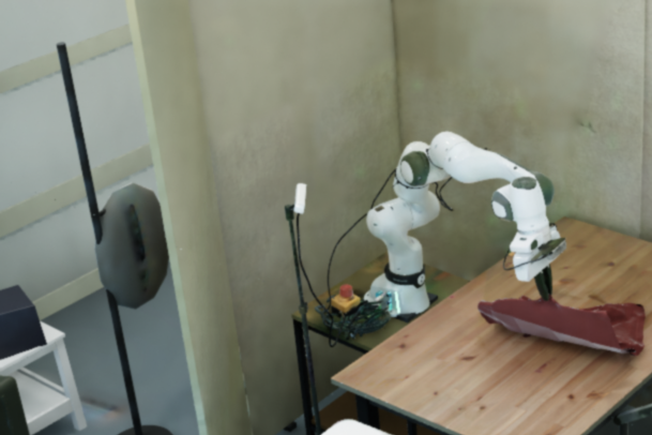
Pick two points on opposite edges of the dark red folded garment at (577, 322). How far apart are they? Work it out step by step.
Real size ≈ 48.6 cm
Opposite edges: (479, 312), (643, 330)
Apparent size = √((643 − 479)² + (330 − 312)²) = 165 px
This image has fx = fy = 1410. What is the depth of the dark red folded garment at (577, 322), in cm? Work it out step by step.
Distance from the camera = focal length × real size ÷ apparent size = 1410 × 48.6 ÷ 165 = 415.3 cm
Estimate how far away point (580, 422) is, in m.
3.77
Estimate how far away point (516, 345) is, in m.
4.12
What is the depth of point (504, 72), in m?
4.70
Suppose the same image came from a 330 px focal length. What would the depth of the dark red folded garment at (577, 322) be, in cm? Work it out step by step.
Distance from the camera = focal length × real size ÷ apparent size = 330 × 48.6 ÷ 165 = 97.2 cm
